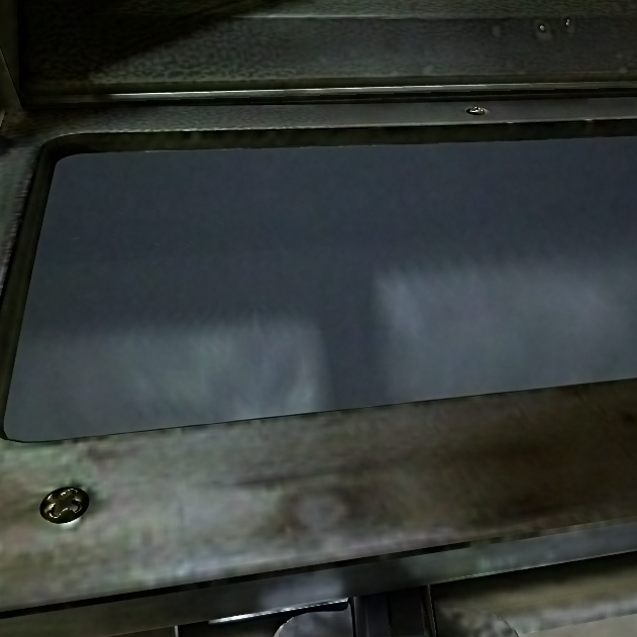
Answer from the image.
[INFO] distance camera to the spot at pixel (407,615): 0.11 meters.
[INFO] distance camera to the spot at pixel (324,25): 0.26 meters.
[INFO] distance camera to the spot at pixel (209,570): 0.10 meters.
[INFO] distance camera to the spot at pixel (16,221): 0.17 meters.
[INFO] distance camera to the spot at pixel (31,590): 0.09 meters.
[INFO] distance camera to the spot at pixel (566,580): 0.14 meters.
